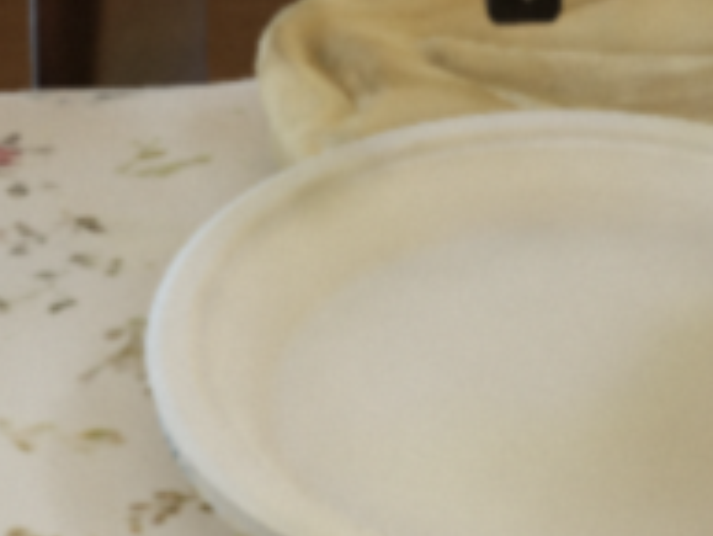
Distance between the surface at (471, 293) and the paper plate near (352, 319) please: 0.04m.
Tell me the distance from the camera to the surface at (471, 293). 1.93m.
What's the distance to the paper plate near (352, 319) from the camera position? 1.92m.
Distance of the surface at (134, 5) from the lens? 2.15m.
